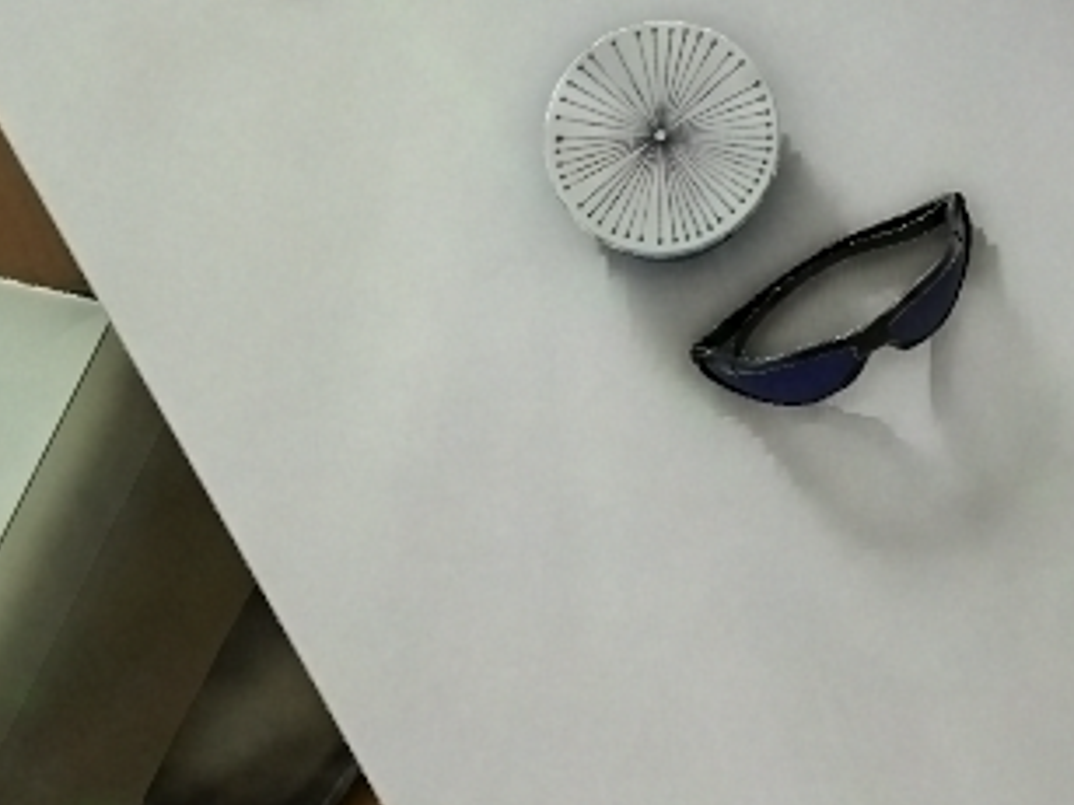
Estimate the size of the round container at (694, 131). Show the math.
True size ≈ 10.4 cm
Opposite edges: (543, 138), (780, 138)
Size in pixels = 780 - 543 = 237 px
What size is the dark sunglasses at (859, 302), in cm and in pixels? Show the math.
True size ≈ 12.8 cm
Opposite edges: (721, 385), (971, 236)
Size in pixels = √((971 - 721)² + (385 - 236)²) = 291 px
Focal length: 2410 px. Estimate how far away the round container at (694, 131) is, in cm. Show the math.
Distance = focal length · true size / size in pixels = 2410 · 10.4 / 237 = 105.8 cm
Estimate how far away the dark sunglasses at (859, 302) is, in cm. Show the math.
Distance = focal length · true size / size in pixels = 2410 · 12.8 / 291 = 106.0 cm
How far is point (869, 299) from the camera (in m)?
1.07
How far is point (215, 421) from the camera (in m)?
1.11
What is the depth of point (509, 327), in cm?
109.4
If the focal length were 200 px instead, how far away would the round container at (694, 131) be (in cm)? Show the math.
Distance = focal length · true size / size in pixels = 200 · 10.4 / 237 = 8.8 cm
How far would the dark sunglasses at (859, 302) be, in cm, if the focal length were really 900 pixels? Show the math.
Distance = focal length · true size / size in pixels = 900 · 12.8 / 291 = 39.6 cm
